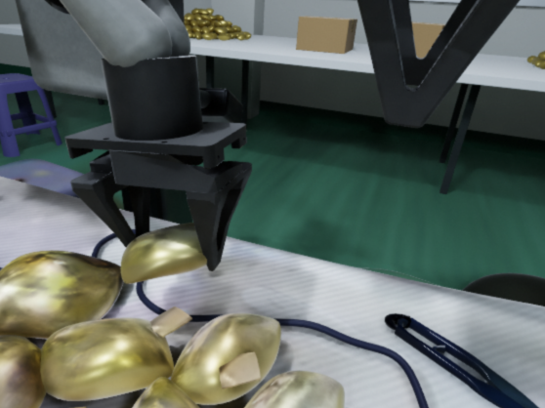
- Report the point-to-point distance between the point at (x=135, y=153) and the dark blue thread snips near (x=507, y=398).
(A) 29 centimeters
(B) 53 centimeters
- A
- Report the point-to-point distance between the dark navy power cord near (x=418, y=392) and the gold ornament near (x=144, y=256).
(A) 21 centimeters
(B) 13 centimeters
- A
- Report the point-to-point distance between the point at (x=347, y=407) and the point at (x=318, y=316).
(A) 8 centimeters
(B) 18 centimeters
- A
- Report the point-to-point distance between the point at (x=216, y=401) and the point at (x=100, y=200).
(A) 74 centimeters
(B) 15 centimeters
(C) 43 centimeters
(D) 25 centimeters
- B
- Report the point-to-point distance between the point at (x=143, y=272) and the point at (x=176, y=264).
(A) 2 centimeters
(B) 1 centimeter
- A
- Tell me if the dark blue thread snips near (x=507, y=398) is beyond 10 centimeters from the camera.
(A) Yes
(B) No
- A
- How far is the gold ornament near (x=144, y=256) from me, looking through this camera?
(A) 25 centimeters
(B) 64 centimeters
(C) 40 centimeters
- A
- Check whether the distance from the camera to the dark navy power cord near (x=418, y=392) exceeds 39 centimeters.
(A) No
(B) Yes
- A
